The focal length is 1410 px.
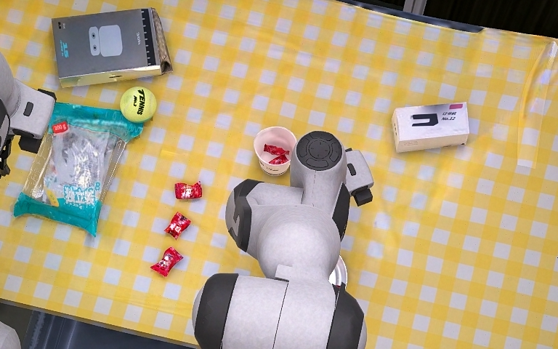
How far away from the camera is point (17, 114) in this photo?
201.7 centimetres

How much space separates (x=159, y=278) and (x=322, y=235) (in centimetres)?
73.7

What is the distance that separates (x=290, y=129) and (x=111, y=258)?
1.315 ft

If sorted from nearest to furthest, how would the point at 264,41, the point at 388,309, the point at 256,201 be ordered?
the point at 256,201 < the point at 388,309 < the point at 264,41

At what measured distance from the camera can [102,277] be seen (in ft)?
8.09

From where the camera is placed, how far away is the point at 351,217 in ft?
8.26

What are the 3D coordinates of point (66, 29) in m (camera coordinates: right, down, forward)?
(-0.389, -0.265, 2.573)

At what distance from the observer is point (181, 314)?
96.41 inches

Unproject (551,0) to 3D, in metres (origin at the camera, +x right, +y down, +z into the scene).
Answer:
(0.577, -0.369, 2.981)

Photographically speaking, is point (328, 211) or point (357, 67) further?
point (357, 67)

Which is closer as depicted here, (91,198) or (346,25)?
(91,198)

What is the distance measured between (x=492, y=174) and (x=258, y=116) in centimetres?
44.0

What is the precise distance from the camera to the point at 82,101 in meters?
2.58

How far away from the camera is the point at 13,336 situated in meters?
2.05

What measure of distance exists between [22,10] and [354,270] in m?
0.79

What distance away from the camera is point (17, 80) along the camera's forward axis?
79.95 inches

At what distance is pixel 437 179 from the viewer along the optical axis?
2.54 metres
